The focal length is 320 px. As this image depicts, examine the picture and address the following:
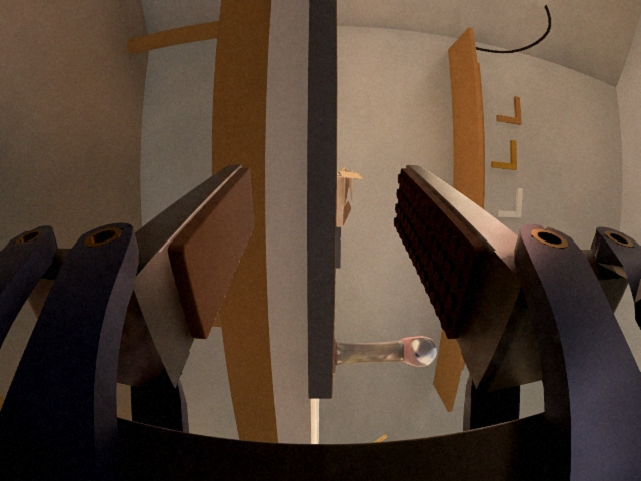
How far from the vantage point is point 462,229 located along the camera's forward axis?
2.06 inches

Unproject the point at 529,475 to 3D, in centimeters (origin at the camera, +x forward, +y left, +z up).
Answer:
(1.4, -1.4, -1.6)

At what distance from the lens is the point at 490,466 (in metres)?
0.016

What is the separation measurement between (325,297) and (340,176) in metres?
0.402

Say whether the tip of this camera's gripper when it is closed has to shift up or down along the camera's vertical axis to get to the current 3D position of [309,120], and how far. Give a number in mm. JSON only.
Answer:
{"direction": "up", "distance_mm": 33}

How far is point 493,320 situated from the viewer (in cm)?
4.3

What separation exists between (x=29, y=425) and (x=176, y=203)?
55mm

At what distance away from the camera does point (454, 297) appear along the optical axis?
5.3 centimetres

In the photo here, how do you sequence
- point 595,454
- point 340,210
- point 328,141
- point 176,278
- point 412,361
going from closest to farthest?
point 595,454 → point 176,278 → point 328,141 → point 412,361 → point 340,210

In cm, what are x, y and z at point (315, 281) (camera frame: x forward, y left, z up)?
(13.1, 0.2, -1.7)

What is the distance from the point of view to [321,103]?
0.117 metres

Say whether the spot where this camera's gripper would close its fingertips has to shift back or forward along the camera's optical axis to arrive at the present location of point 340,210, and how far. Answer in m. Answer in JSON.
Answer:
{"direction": "forward", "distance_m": 0.432}

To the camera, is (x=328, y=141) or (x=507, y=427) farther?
(x=328, y=141)

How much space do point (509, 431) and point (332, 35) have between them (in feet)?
0.445

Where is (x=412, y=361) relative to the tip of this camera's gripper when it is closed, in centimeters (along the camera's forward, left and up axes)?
(32.9, -13.4, -19.1)

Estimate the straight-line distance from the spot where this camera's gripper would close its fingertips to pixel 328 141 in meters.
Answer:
0.032

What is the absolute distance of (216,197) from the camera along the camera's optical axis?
2.67 inches

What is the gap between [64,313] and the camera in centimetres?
2.3

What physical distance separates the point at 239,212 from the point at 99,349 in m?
0.065

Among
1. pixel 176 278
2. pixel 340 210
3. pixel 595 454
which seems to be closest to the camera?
pixel 595 454

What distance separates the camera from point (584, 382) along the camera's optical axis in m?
0.016

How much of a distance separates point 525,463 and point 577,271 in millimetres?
25

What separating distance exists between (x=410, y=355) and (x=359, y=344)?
0.081 meters

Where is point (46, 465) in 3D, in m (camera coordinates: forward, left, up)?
(0.010, 0.016, -0.013)

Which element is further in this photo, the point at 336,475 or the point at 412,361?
the point at 412,361

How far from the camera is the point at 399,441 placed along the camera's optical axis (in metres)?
0.019

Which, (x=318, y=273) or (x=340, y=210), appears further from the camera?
(x=340, y=210)
